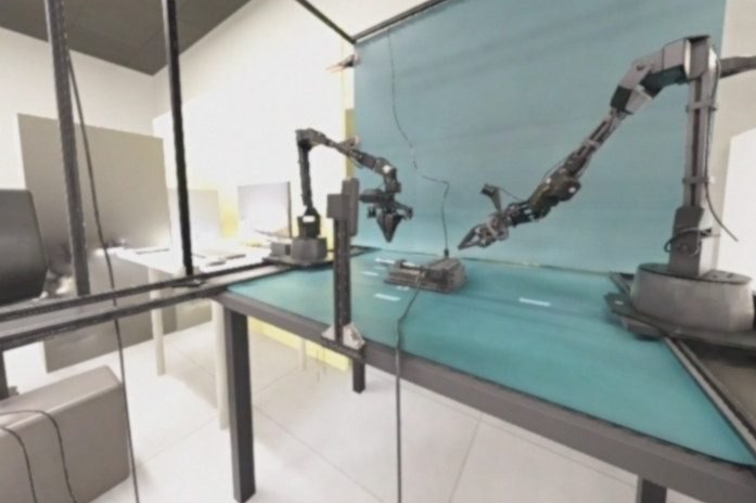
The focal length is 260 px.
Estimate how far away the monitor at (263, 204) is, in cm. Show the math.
Physical size ≈ 32.1 cm
Edge pixels: (263, 183), (265, 239)
Apparent size = √((265 − 263)² + (239 − 183)²) = 56 px
Distance = focal length × physical size ÷ apparent size = 260 × 32.1 ÷ 56 = 149.0 cm
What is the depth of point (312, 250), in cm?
87.8
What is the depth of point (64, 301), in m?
0.543
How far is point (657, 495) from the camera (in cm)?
72.0
